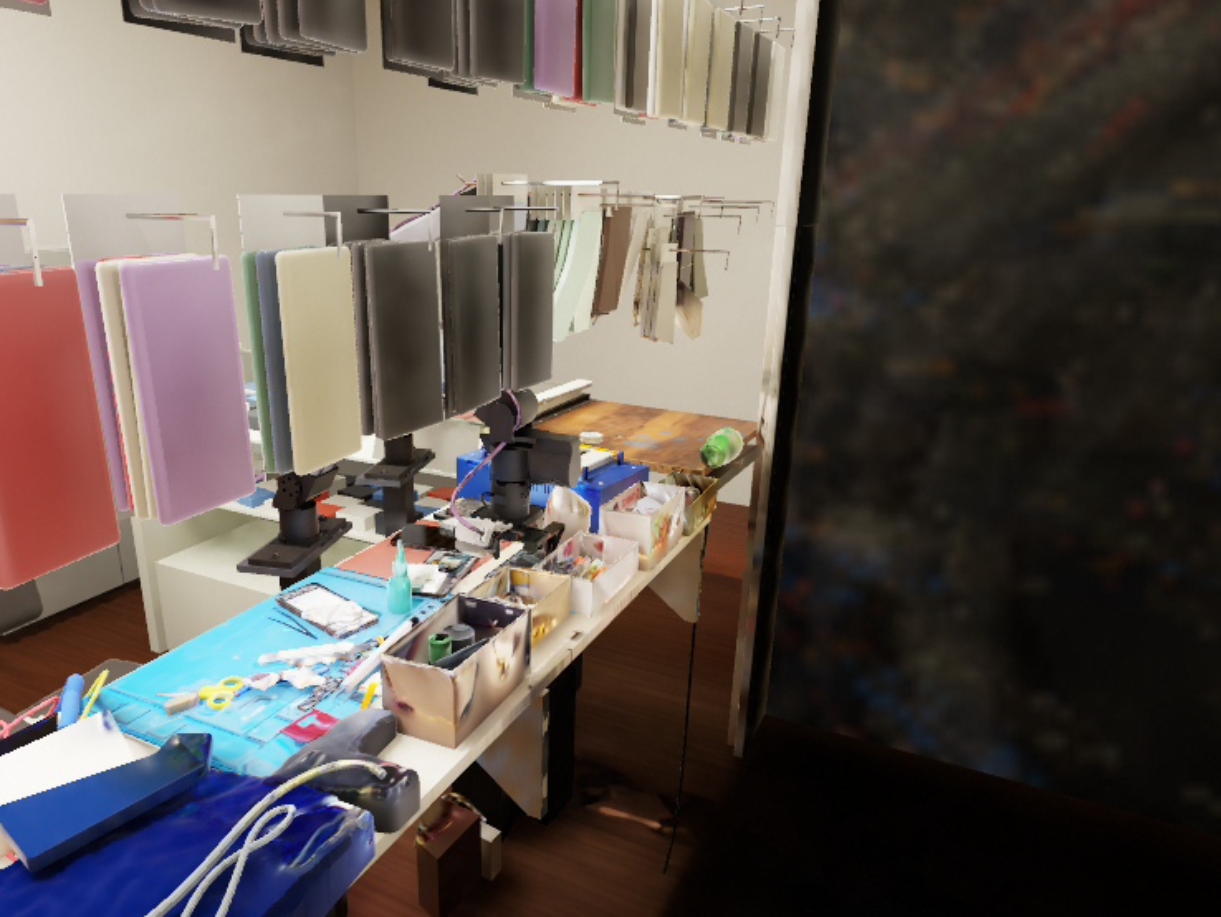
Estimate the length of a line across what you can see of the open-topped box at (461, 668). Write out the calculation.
Real span ≈ 13.3 cm
Edge pixels: (417, 624), (499, 705)
Span in the image = √((499 − 417)² + (705 − 624)²) = 115 px
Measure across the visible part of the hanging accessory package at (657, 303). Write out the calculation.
Real span ≈ 16.6 cm
Edge pixels: (656, 342), (661, 243)
Span in the image = √((661 − 656)² + (342 − 243)²) = 99 px
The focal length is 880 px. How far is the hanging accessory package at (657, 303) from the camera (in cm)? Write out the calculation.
Depth = focal length × real span / span in the image = 880 × 16.6 / 99 = 147.6 cm
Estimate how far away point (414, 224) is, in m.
1.70
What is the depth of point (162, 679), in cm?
106.7
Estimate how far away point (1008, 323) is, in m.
1.89
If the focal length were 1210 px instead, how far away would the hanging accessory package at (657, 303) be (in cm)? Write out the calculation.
Depth = focal length × real span / span in the image = 1210 × 16.6 / 99 = 202.9 cm
